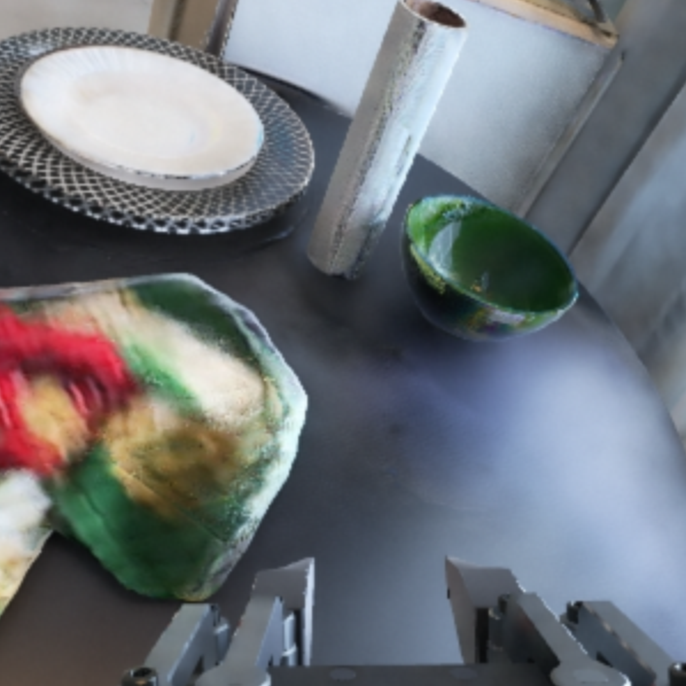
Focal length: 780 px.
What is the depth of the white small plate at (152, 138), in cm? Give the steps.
Actual span ≈ 19.1 cm
Endpoints: (18, 71), (258, 151)
Span in pixels = √((258 − 18)² + (151 − 71)²) = 253 px
Depth = focal length × actual span / span in pixels = 780 × 19.1 / 253 = 58.9 cm
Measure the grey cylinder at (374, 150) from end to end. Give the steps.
Actual span ≈ 20.5 cm
Endpoints: (323, 270), (439, 2)
Span in pixels = √((439 − 323)² + (270 − 2)²) = 292 px
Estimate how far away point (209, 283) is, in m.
0.536
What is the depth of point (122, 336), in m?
0.464
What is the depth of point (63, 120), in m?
0.566
